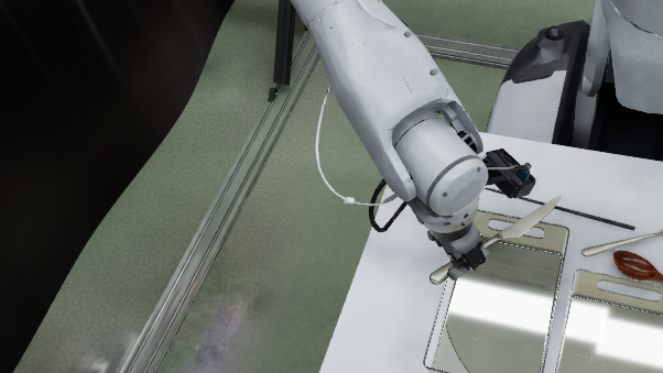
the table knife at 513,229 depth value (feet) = 3.5
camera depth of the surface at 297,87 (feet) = 7.5
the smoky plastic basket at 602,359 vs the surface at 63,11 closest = smoky plastic basket at 602,359
